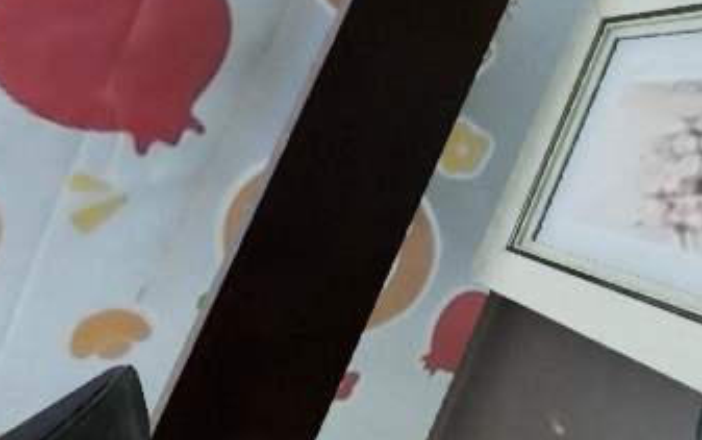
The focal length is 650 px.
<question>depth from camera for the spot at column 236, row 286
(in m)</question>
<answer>0.243 meters, roughly.</answer>
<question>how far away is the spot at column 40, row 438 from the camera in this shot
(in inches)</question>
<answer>It's 3.1 inches away.</answer>
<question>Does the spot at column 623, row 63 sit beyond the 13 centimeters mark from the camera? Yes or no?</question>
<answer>Yes</answer>
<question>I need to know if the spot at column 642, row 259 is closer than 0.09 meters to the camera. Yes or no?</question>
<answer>No</answer>
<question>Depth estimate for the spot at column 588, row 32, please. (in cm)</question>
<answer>I'd say 27.2 centimeters.</answer>
